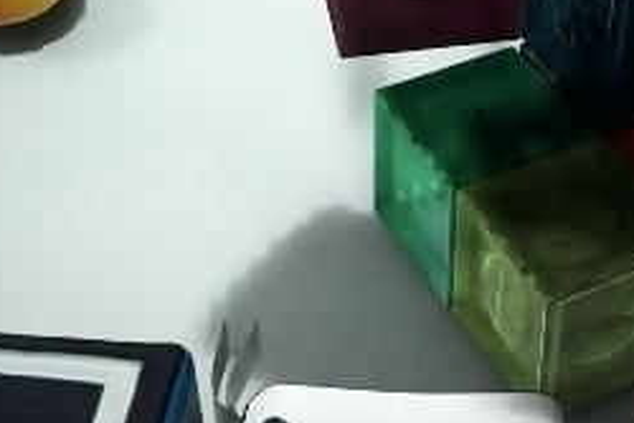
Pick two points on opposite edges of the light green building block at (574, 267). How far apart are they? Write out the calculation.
Real span ≈ 7.5 cm
Opposite edges: (529, 162), (624, 384)
Span in the image = √((624 - 529)² + (384 - 162)²) = 241 px
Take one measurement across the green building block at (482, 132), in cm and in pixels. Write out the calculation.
Real span ≈ 7.5 cm
Opposite edges: (385, 225), (542, 76)
Span in the image = √((542 - 385)² + (225 - 76)²) = 216 px
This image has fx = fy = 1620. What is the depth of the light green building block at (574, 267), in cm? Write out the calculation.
Distance = focal length × real span / span in the image = 1620 × 7.5 / 241 = 50.4 cm
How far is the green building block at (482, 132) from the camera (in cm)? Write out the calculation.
Distance = focal length × real span / span in the image = 1620 × 7.5 / 216 = 56.2 cm
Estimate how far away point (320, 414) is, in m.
0.393
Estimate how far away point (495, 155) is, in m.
0.510
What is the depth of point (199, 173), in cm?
57.5
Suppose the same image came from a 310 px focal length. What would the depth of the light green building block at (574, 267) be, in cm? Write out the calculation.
Distance = focal length × real span / span in the image = 310 × 7.5 / 241 = 9.6 cm
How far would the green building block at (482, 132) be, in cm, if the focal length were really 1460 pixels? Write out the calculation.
Distance = focal length × real span / span in the image = 1460 × 7.5 / 216 = 50.7 cm
